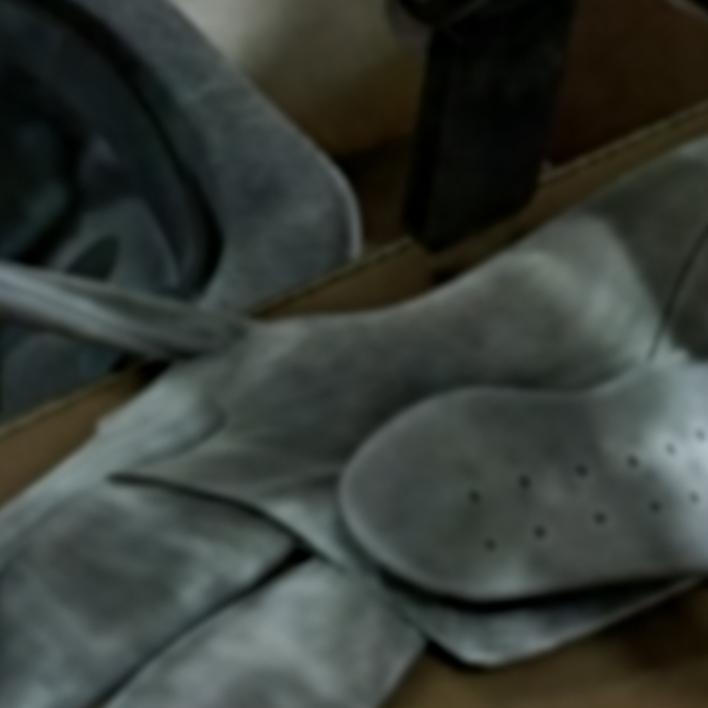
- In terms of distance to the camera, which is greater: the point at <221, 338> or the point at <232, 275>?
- The farther one is the point at <232, 275>.
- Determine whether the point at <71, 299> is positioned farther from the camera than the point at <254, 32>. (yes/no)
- no
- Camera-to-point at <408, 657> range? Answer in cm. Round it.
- Depth: 30 cm.
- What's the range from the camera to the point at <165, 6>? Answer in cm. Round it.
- 59 cm, roughly.
